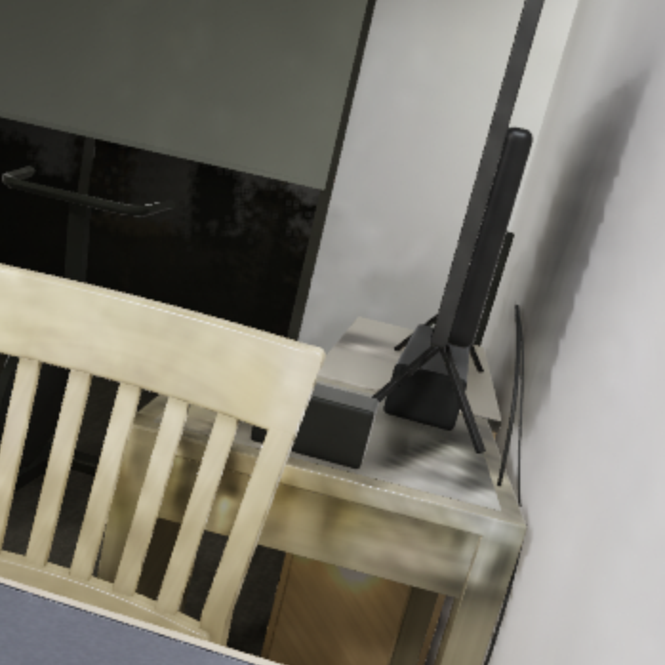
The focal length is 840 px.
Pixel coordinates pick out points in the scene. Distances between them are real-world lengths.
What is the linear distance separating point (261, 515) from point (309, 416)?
0.197m

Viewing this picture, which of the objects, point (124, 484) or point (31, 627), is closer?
point (31, 627)

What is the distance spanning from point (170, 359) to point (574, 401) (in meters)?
0.485

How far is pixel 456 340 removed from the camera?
1199mm

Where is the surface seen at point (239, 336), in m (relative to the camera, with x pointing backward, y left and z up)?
(-0.947, 0.106, -0.005)

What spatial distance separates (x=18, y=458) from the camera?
37.89 inches

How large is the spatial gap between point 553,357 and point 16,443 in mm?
792

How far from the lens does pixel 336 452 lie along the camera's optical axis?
3.530 feet

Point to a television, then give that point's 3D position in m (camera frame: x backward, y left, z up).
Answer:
[465,315], at (-1.192, -0.182, 0.021)

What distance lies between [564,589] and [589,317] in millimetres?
414

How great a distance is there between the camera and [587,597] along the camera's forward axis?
2.338ft

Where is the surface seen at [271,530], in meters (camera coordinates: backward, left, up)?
(-1.072, 0.079, -0.258)

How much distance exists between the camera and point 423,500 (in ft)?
3.395

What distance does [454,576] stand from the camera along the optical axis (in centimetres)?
106.2

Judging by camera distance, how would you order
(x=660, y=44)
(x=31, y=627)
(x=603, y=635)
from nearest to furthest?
(x=31, y=627) < (x=603, y=635) < (x=660, y=44)

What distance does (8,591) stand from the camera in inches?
21.44

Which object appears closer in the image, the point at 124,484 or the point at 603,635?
the point at 603,635

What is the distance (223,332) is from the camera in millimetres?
952

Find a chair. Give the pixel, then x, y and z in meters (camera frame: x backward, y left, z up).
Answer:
[128, 328], at (-0.971, 0.238, 0.004)
